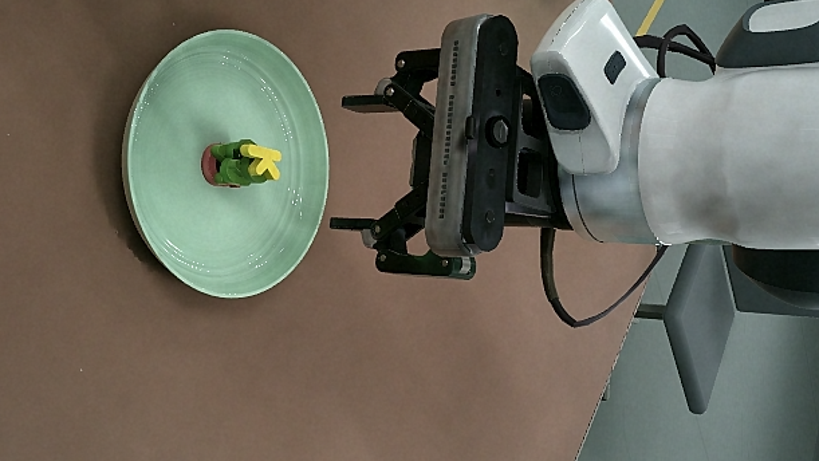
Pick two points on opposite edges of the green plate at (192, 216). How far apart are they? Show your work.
Physical size: about 19.8 cm
Edge pixels: (225, 29), (225, 297)
Size in the image = 297 - 29 = 268 px
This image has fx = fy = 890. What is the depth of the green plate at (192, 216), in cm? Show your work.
Depth = focal length * physical size / size in the image = 890 * 19.8 / 268 = 65.8 cm
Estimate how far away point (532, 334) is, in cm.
113.6
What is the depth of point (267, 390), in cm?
73.2
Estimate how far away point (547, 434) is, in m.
1.176
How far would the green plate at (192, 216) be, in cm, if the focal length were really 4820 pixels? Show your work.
Depth = focal length * physical size / size in the image = 4820 * 19.8 / 268 = 356.1 cm
